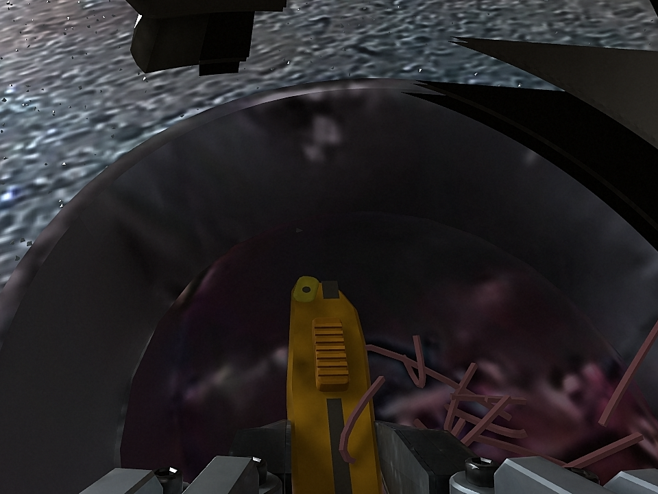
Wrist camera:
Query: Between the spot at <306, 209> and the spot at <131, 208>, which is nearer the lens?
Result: the spot at <131, 208>
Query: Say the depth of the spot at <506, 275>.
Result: ~18.6 cm
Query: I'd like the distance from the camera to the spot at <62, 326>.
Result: ~13.0 cm
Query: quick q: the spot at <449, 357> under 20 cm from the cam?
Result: yes
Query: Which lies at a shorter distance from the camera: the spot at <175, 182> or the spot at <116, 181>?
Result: the spot at <116, 181>
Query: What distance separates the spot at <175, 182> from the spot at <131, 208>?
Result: ~2.1 cm
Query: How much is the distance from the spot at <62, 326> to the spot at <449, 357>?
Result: ~12.7 cm
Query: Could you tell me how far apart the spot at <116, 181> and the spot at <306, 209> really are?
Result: ~10.2 cm
